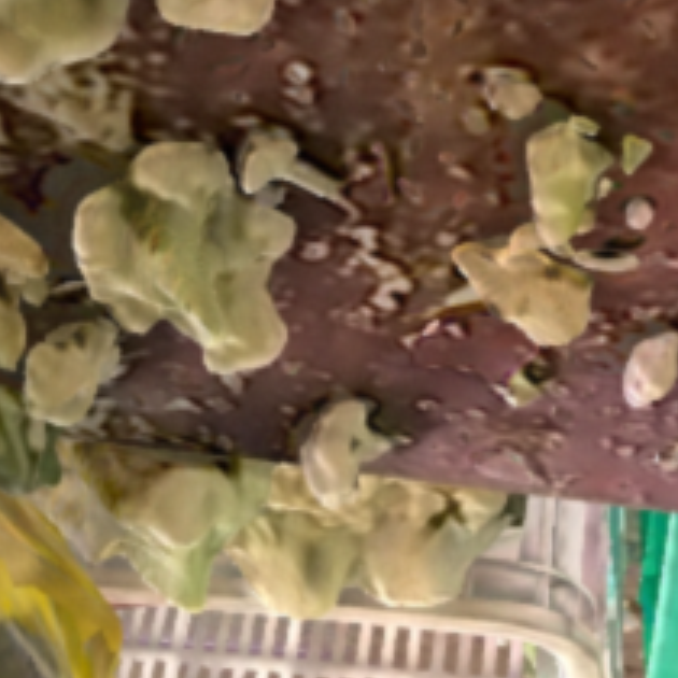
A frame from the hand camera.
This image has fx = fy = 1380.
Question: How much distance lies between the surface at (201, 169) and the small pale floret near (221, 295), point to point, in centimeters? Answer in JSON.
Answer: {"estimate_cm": 3.6}

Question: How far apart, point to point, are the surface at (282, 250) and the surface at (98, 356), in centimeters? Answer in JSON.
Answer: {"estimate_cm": 7.1}

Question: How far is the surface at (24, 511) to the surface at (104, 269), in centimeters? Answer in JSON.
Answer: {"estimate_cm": 12.7}

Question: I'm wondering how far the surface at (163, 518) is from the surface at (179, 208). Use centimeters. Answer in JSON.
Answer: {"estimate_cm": 14.0}

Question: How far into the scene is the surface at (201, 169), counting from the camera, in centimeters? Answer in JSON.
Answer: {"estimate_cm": 34.3}

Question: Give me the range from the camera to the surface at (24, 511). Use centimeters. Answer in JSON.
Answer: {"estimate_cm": 43.9}

